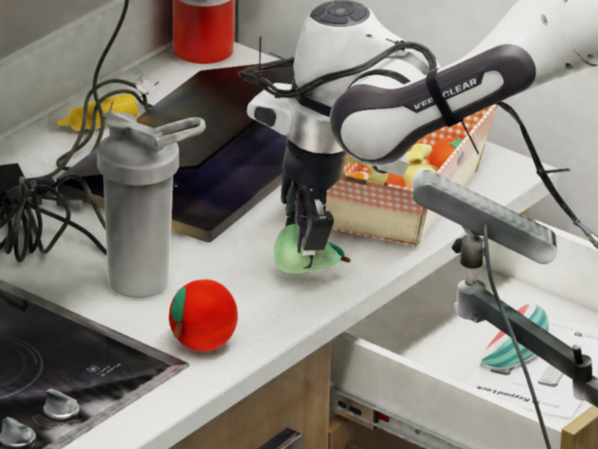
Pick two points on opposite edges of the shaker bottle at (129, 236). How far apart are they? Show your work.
True size ~ 7.9 cm
Edges: (105, 236), (170, 236)
Size in pixels = 170 - 105 = 65 px
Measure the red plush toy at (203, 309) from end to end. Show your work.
True size ~ 8.6 cm
Edges: (203, 279), (203, 351)
Size in pixels = 351 - 279 = 72 px
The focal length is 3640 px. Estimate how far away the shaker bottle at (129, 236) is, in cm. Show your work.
Distance from the camera = focal length * true size / size in pixels = 3640 * 7.9 / 65 = 442.4 cm
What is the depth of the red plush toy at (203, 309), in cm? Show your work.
Distance from the camera = focal length * true size / size in pixels = 3640 * 8.6 / 72 = 434.8 cm
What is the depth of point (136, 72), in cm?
496.0
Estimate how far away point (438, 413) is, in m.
4.487
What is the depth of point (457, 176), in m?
4.667
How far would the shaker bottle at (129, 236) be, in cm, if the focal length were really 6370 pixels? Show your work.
Distance from the camera = focal length * true size / size in pixels = 6370 * 7.9 / 65 = 774.2 cm
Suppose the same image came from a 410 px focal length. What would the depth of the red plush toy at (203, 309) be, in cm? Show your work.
Distance from the camera = focal length * true size / size in pixels = 410 * 8.6 / 72 = 49.0 cm
